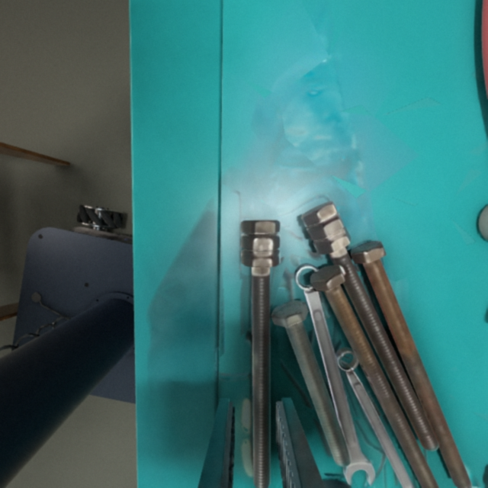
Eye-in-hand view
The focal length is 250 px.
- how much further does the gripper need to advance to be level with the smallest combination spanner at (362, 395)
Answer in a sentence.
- It's 0.6 inches.
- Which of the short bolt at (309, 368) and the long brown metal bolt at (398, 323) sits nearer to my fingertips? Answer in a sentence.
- It's the short bolt.
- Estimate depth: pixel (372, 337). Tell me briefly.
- 5.3 inches from the camera.
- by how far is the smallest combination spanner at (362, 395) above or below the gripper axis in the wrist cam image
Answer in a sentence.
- The smallest combination spanner at (362, 395) is 0.2 inches up.
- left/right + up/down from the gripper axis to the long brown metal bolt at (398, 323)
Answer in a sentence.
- The in-plane displacement from the gripper axis to the long brown metal bolt at (398, 323) amounts to 3.0 inches right and 2.0 inches up.
